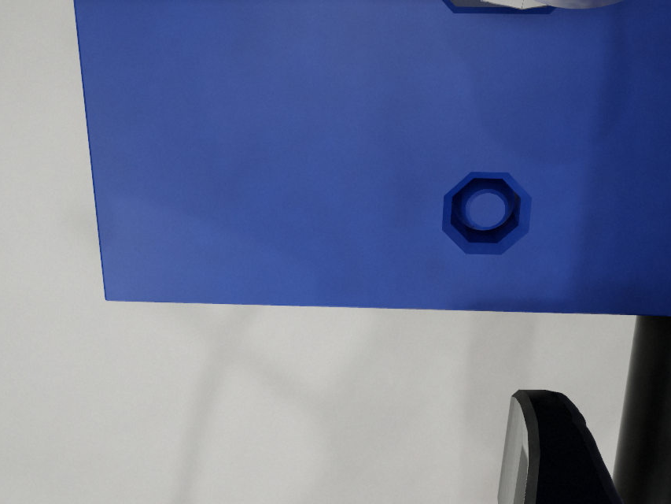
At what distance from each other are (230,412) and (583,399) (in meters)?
0.087

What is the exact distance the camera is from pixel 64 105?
0.610 feet

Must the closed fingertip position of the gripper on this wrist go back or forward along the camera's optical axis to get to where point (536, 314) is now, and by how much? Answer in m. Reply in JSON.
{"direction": "forward", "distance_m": 0.080}

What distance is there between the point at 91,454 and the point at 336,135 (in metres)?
0.157

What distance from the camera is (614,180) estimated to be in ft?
0.301

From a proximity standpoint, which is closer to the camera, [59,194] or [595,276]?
[595,276]

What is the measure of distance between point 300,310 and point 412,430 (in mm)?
43

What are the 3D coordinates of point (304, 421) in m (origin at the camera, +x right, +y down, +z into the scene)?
(-0.008, 0.043, 0.213)

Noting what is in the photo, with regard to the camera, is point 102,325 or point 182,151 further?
point 102,325

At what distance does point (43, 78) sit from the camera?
0.604 feet

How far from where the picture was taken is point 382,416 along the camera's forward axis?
0.212m

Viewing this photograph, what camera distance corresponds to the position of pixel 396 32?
0.087 meters

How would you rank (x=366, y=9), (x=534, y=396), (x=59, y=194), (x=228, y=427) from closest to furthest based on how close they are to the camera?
(x=366, y=9) → (x=534, y=396) → (x=59, y=194) → (x=228, y=427)

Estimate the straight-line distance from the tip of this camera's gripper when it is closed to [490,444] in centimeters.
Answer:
9.6

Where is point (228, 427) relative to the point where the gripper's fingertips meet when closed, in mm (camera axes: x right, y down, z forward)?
(-71, 17, 95)

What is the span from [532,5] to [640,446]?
0.066 metres

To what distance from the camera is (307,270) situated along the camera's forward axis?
0.320 ft

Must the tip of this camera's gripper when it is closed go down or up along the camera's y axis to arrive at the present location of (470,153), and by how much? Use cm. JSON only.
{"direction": "up", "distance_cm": 3.8}

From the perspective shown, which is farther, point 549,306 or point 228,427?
point 228,427

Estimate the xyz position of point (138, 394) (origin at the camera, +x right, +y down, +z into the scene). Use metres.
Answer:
(-0.049, 0.036, 0.212)

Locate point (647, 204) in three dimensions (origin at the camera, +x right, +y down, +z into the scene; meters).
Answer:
(0.034, -0.005, 0.092)

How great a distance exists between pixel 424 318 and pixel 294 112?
0.386 feet

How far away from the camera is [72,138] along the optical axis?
0.189 m

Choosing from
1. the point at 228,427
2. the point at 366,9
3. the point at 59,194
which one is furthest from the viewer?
the point at 228,427

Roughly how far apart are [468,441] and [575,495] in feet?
0.426

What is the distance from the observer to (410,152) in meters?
0.092

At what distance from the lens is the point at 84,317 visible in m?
0.205
